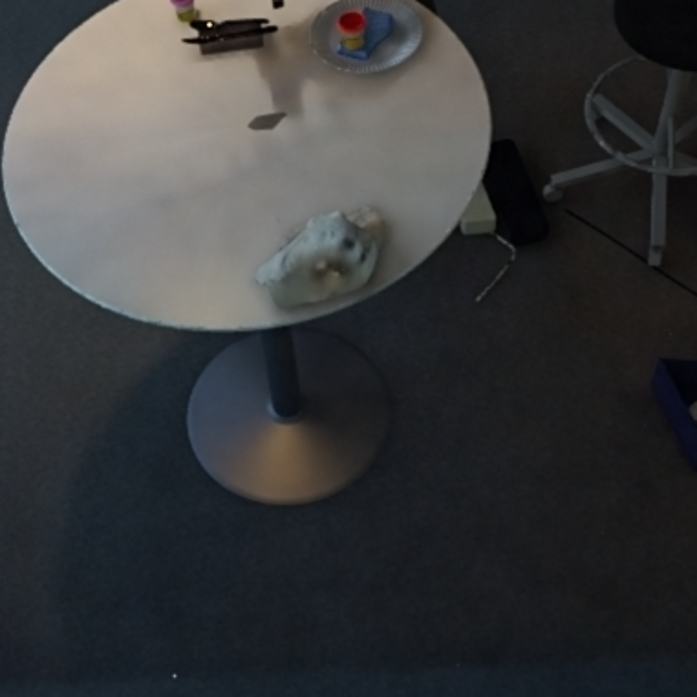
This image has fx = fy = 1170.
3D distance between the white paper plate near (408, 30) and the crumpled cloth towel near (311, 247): 0.60 m.
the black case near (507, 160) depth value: 3.48 m.
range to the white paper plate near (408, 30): 2.28 m.
